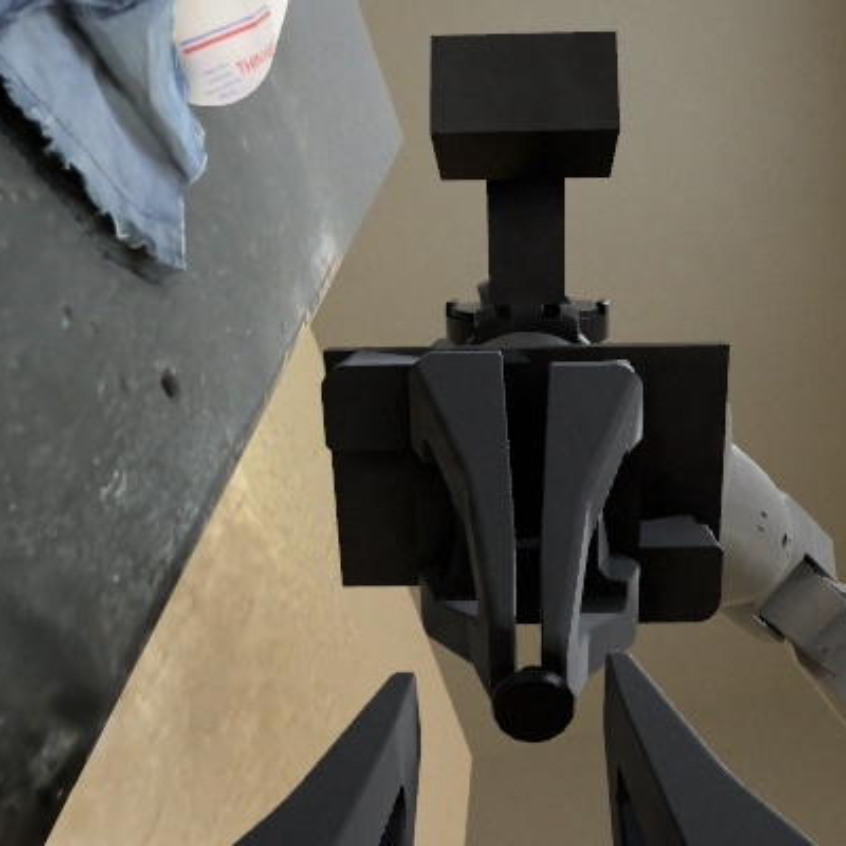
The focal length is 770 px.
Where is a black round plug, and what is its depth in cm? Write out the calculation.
Pixel: (540, 703)
Opposite edges: (497, 727), (567, 685)
Size in the image = sqrt((567 - 497)^2 + (727 - 685)^2) = 82 px
Real size ≈ 1.1 cm
Distance from the camera = focal length * real size / size in the image = 770 * 1.1 / 82 = 10.3 cm
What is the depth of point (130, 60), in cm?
36.9
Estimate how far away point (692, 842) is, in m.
0.062
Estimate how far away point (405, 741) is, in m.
0.098
